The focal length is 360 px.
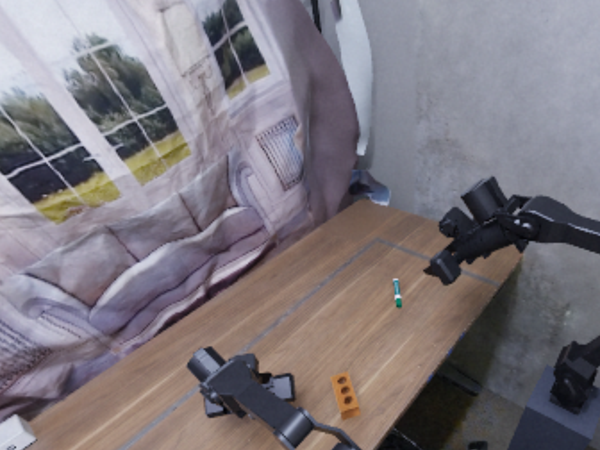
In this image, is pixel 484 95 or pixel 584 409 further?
pixel 484 95

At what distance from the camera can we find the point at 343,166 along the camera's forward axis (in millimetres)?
1463

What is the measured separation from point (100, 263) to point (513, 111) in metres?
1.191

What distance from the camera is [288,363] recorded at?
933 mm

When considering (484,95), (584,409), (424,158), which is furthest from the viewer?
(424,158)

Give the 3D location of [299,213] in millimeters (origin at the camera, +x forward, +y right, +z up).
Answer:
(1357, 22, 21)

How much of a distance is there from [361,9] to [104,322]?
1.215 m

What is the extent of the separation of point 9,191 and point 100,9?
39.5 centimetres

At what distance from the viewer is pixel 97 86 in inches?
35.69

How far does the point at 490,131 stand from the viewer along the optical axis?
3.545 ft

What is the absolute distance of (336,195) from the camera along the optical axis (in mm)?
1512

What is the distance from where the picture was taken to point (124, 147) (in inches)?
37.49

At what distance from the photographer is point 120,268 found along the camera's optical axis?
1.084m

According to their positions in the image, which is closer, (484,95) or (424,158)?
(484,95)

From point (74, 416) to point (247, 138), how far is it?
34.84 inches

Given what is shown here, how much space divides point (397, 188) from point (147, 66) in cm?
91.9

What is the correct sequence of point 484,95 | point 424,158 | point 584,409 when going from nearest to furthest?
point 584,409 → point 484,95 → point 424,158

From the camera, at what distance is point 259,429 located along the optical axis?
787 millimetres

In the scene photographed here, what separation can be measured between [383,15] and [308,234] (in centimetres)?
75.5

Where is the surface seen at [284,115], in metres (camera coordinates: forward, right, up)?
(1.220, -0.017, 0.311)

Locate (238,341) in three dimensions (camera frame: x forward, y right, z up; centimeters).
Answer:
(104.3, -16.3, -35.0)

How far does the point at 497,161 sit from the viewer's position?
109.4cm
